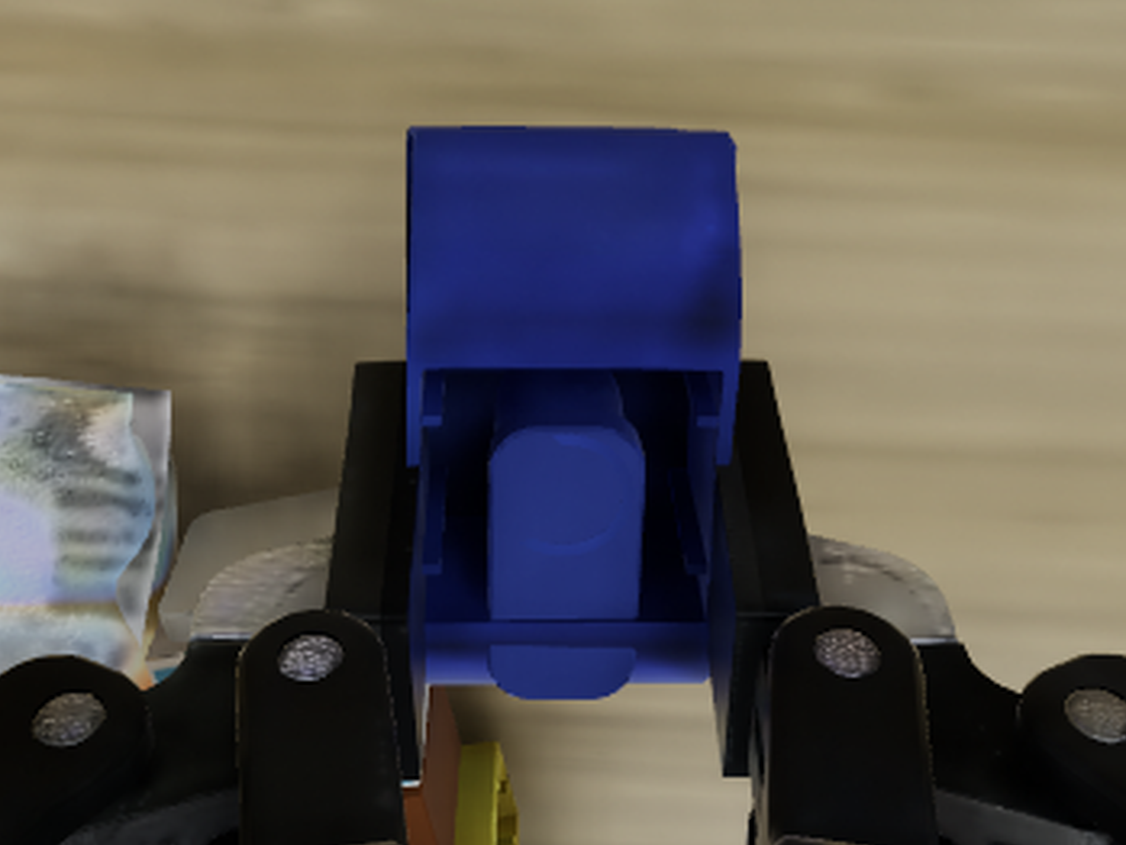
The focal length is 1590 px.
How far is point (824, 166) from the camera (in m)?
0.220
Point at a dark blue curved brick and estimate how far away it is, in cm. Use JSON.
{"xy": [624, 359], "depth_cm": 14.6}
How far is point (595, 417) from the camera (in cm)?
15.1
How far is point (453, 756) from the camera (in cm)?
24.9
